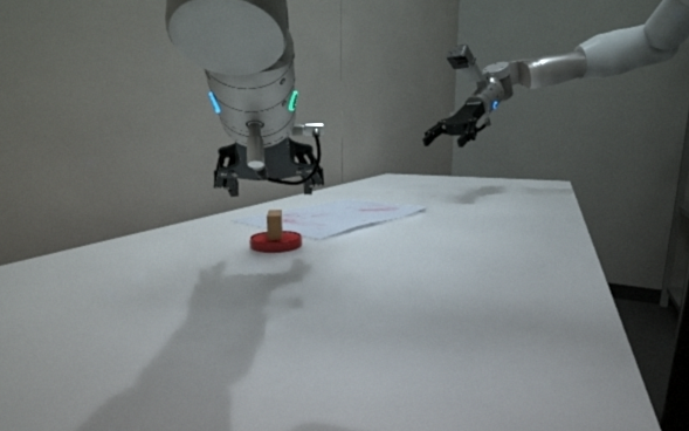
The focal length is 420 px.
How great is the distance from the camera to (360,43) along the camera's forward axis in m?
1.27

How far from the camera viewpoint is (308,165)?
1.309 feet

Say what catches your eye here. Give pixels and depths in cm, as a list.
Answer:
- wooden block (274, 218): 50.1 cm
- red disc (276, 246): 49.7 cm

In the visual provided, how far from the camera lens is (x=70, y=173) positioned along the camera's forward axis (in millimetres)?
536

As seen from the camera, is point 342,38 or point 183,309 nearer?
point 183,309

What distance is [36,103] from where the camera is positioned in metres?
0.50

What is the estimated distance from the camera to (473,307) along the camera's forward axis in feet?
1.11

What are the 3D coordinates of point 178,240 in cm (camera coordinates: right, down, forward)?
(-22.1, 3.4, 56.5)

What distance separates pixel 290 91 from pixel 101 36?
1.377ft

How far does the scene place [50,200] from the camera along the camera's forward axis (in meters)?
0.52

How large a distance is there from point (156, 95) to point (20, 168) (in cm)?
21.7

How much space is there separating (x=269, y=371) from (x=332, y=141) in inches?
37.71

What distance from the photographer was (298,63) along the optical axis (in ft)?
3.22

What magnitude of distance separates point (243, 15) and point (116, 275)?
0.33 metres

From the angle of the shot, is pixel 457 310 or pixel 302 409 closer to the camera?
pixel 302 409

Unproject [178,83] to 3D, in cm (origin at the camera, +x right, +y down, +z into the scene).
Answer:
(-26.3, -20.8, 67.6)

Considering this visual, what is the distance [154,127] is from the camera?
642 millimetres

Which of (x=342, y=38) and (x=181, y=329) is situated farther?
(x=342, y=38)
